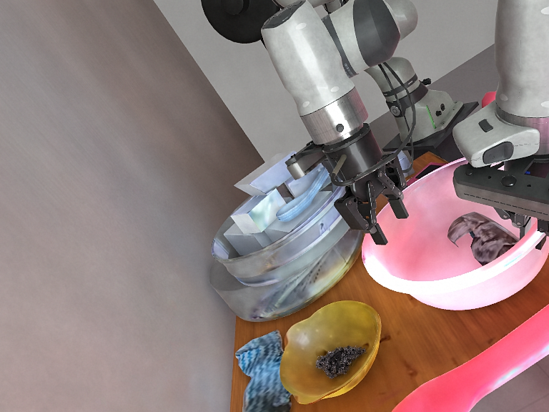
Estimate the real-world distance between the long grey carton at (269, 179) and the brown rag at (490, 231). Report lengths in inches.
16.8
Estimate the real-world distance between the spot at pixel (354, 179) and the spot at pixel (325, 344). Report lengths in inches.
14.3
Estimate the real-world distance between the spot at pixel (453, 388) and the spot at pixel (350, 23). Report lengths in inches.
18.9
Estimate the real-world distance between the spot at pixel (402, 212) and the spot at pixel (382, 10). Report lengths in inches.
11.9
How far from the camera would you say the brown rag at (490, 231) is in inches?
25.9
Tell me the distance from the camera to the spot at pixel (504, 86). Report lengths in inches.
15.1
